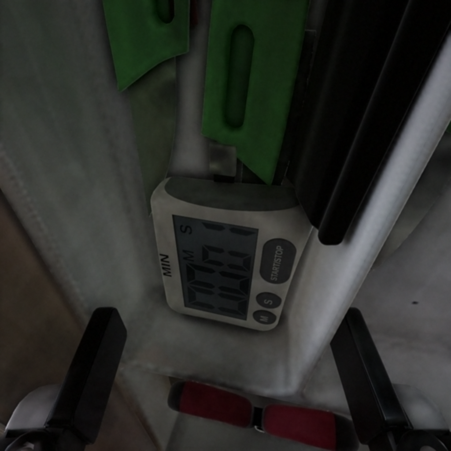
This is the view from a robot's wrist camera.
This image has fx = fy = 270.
### Is the separation between the green utensil at 246,83 and the tool tip below 40 millimetres? Return a boolean.
false

### By how much should the gripper move forward to bring its tips level with the digital timer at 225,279, in mm? Reply in plain English.
Along where the gripper points, the separation between its tips and the digital timer is 8 millimetres.

### Along the gripper's axis, how far is the point at 436,246 ahead of the jaws, in mm? Reply in plain English.
Looking down the gripper's axis, the fingertips are behind the point at 436,246 by 6 millimetres.

### How far away along the pointing direction is the point at 142,315 from the gripper fingertips, in mm? Reply in plain English.
Depth-wise, along the approach, the point at 142,315 lies in front of the fingers by 14 millimetres.

### How far left or right of the fingertips is the point at 142,315, in mm? Reply in plain English.
The side offset from the fingertips to the point at 142,315 works out to 47 millimetres to the left.

